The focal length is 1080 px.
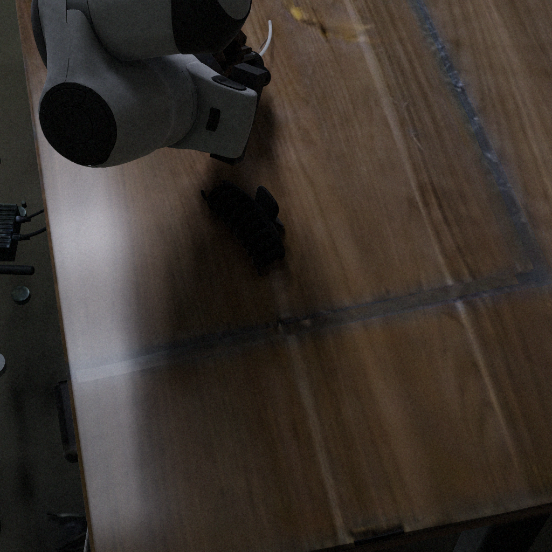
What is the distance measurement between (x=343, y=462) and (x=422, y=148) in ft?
1.256

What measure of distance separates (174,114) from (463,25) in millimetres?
498

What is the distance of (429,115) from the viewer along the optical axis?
1.211m

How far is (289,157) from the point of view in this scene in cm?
117.7

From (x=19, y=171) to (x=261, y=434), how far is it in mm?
1421

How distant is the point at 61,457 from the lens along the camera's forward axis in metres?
1.918

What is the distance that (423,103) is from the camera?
48.06 inches

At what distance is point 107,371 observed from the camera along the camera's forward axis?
103.3 cm

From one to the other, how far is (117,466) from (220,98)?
346 millimetres

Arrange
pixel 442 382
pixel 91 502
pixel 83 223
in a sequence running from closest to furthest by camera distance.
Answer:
pixel 91 502, pixel 442 382, pixel 83 223

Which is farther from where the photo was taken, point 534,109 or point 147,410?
point 534,109

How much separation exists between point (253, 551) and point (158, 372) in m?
0.198

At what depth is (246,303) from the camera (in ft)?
3.528

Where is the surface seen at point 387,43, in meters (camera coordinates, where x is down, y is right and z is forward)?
(-0.273, 0.131, 1.271)

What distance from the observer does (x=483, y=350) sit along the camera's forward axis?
104.8 centimetres

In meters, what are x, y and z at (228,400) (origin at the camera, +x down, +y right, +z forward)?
(0.118, -0.044, 1.017)

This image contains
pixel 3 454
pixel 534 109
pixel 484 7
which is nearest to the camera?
pixel 534 109

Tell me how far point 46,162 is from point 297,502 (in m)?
0.470

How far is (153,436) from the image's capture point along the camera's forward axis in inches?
39.22

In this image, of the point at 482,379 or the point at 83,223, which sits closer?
the point at 482,379

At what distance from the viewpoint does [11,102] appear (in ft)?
7.778

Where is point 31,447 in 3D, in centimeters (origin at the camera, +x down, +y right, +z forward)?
(30.6, -43.7, 192.9)
